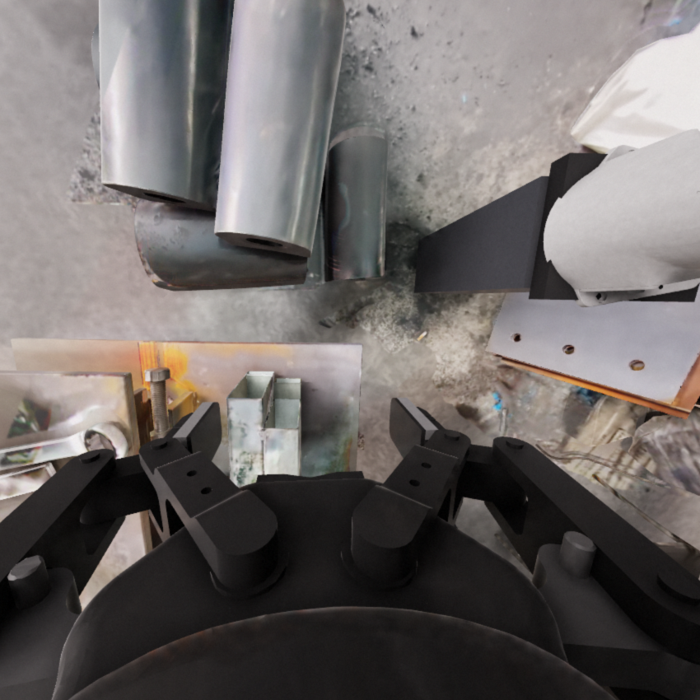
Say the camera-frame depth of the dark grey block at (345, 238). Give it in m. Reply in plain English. 0.659 meters, roughly.
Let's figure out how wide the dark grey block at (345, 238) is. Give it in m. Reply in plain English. About 0.146 meters.
